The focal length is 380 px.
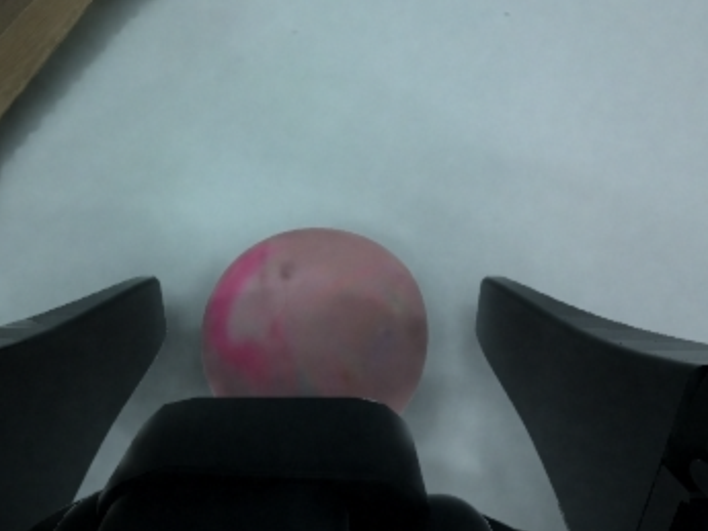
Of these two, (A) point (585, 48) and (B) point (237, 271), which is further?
(A) point (585, 48)

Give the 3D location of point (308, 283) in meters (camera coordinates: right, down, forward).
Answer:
(-0.012, 0.004, 0.091)

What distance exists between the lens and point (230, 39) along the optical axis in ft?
0.635

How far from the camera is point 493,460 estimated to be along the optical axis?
0.438ft

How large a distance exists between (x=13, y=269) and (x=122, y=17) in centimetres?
15.1

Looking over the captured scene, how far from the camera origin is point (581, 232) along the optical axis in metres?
0.172

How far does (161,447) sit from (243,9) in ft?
0.815

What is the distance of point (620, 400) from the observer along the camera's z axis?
0.068 m

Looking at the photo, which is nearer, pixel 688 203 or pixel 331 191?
pixel 331 191

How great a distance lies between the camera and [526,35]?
22.1 centimetres

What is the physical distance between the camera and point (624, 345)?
0.228ft

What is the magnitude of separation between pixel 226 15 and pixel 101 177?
12.1 centimetres

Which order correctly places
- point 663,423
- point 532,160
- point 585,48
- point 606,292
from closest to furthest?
point 663,423
point 606,292
point 532,160
point 585,48

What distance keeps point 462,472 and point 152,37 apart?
0.244m

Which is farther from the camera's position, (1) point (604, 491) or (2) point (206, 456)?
(1) point (604, 491)

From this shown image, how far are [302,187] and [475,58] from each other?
131 millimetres

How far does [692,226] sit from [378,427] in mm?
215

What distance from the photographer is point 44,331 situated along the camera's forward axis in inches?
2.84

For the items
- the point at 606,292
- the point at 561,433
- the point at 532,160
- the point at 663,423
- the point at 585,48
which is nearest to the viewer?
the point at 663,423

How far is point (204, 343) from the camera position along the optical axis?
101 millimetres

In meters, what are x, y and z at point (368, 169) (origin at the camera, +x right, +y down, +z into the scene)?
(0.005, -0.046, 0.171)

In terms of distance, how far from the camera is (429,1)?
0.225 metres

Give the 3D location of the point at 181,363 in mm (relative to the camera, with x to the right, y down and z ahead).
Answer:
(-61, 33, 131)
